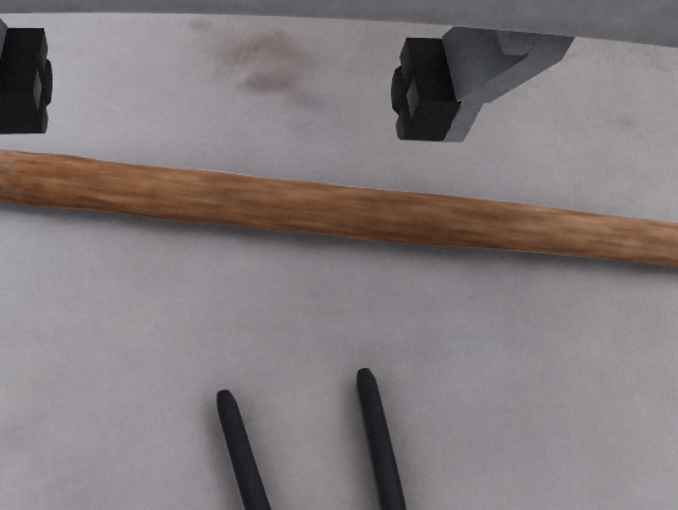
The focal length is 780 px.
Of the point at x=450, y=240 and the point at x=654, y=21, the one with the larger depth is the point at x=450, y=240.
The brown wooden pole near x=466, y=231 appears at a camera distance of 35.5 centimeters.
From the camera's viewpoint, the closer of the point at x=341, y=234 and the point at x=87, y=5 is the point at x=87, y=5.
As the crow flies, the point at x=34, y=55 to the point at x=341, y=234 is 22.1 centimeters.
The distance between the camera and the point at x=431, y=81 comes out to 16.0 centimeters.
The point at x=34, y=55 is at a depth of 14.6 centimeters.
